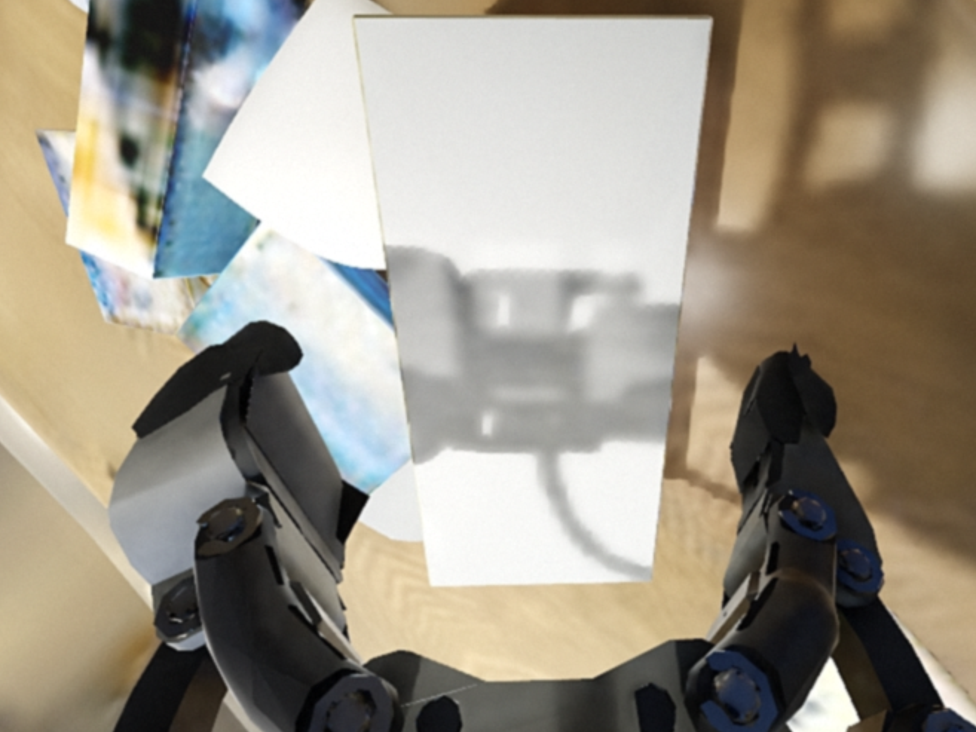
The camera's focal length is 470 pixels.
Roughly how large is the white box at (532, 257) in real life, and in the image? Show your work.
Real span ≈ 16.0 cm
Edges: (532, 14), (532, 583)
Span in pixels = 583 − 14 = 569 px
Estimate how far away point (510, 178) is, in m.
0.110
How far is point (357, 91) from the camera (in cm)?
16.6
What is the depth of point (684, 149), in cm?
10.9
